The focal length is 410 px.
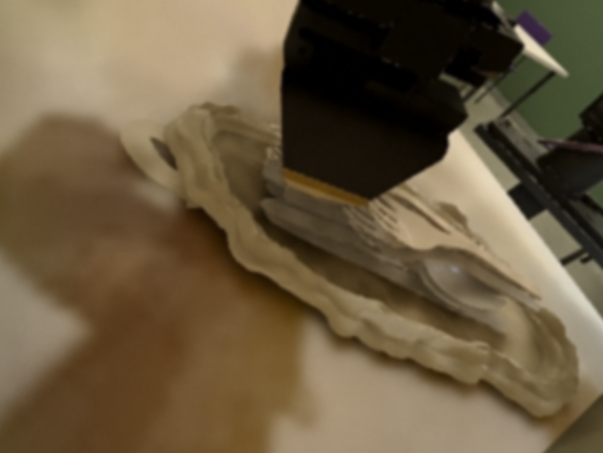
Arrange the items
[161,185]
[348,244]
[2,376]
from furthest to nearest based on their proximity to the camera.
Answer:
[348,244], [161,185], [2,376]

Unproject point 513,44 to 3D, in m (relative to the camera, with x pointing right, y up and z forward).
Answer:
(0.058, 0.050, 0.108)

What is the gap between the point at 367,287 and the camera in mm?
215

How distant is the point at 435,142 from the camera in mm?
135

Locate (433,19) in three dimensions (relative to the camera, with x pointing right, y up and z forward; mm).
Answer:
(34, 53, 101)

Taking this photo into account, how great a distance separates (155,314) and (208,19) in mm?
230

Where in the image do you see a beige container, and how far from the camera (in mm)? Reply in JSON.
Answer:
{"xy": [195, 136], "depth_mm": 195}

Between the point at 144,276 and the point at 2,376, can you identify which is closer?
the point at 2,376

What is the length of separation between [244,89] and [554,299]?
287mm

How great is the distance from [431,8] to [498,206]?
321 mm

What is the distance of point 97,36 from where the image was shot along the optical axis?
213mm

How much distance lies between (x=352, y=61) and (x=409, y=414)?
15.0 cm

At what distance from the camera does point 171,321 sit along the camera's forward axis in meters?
0.152

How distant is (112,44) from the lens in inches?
8.53

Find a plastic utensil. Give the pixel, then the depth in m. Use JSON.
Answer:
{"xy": [396, 276], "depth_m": 0.226}

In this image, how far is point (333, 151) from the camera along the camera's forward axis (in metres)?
0.140

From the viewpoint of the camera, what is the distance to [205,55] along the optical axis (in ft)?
0.852

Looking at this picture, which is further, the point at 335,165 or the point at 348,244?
the point at 348,244

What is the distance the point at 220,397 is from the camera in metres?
0.148
